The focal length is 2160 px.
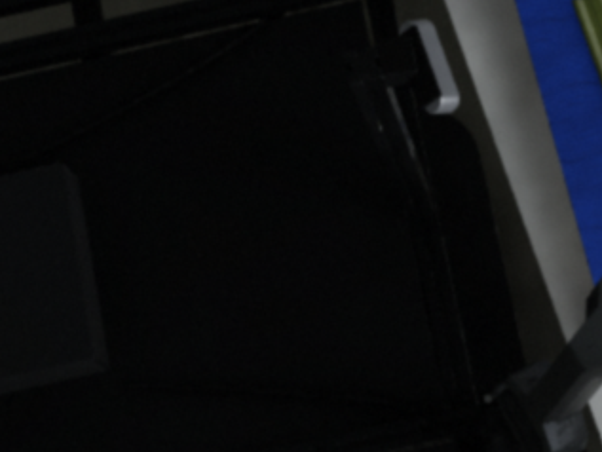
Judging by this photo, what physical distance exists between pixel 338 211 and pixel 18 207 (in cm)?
35.8

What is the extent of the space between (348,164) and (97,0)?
14.47 inches

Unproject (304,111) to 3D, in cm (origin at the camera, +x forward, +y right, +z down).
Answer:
(248.1, 0.4, -13.2)

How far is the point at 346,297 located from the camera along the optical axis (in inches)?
95.41

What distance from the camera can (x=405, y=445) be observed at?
235.1 centimetres

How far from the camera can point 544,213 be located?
2403mm

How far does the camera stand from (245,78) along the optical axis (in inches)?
98.44

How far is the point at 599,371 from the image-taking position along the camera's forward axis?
1957mm

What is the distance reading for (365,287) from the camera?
242.3 cm

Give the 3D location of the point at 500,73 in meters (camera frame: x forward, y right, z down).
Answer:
(2.448, 0.226, -0.174)

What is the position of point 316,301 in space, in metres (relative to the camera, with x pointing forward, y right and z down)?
(2.428, 0.017, 0.084)

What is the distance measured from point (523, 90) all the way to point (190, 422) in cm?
52.9

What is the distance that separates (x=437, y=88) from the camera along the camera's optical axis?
6.298 feet

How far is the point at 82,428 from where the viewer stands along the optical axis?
7.986 ft

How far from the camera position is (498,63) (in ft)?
8.041
